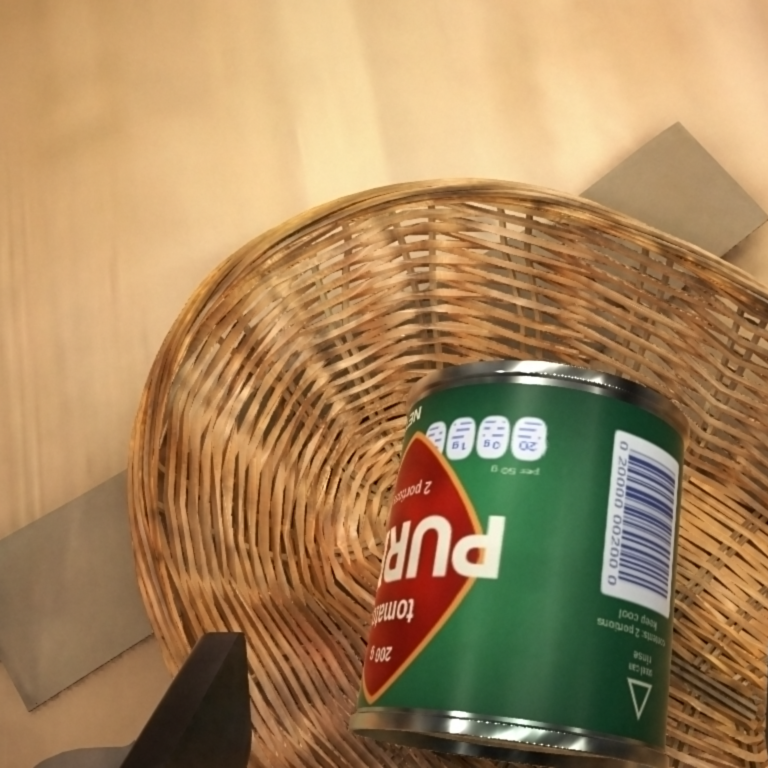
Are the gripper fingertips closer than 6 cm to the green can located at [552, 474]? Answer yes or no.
yes

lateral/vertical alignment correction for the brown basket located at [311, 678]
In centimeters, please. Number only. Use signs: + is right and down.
(-4.6, +3.8)

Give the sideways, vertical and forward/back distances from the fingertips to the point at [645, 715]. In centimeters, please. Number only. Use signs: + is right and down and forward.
(+2.7, +2.6, +2.4)

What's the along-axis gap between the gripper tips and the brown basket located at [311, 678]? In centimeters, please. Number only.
6.0

